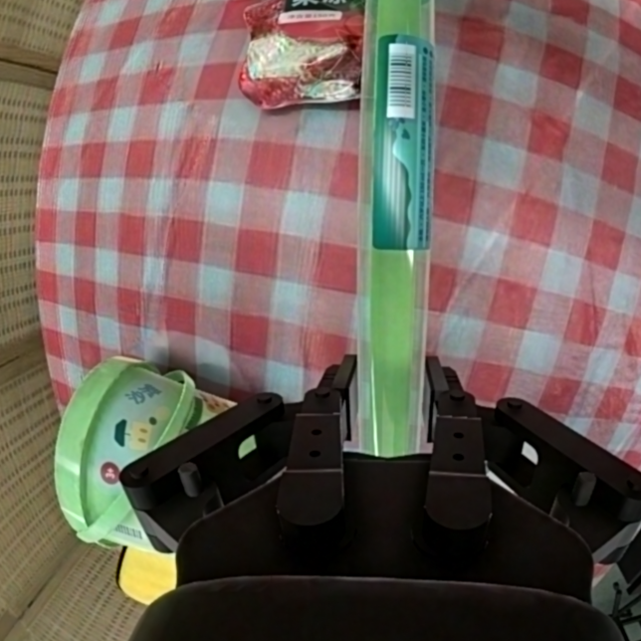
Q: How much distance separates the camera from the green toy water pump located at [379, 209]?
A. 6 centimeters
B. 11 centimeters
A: B.
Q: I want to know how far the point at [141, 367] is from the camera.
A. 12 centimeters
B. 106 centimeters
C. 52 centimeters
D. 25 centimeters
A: D.
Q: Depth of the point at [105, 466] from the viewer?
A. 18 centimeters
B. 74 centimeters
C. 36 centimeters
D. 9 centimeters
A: A.
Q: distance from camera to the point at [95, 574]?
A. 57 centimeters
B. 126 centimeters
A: A.
